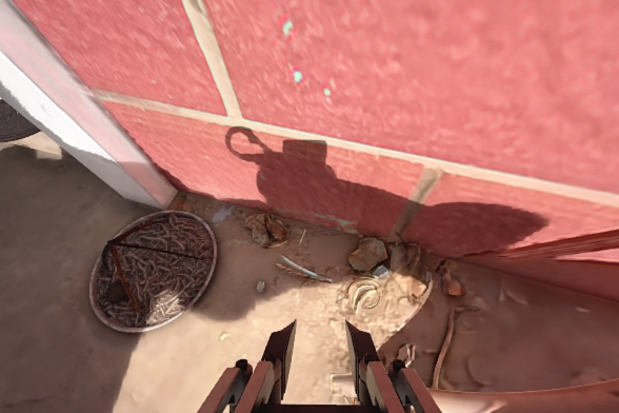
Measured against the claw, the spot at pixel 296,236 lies left.
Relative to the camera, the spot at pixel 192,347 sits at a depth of 308 mm.
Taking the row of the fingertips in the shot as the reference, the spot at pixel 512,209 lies above it.
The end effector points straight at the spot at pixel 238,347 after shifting 100 mm left and 86 mm down.
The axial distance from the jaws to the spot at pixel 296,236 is 192 mm.
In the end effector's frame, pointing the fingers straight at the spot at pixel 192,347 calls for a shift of 155 mm left and 86 mm down.
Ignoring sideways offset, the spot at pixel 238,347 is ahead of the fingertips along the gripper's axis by 126 mm.
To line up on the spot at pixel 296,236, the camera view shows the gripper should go up.
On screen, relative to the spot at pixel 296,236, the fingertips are lower.
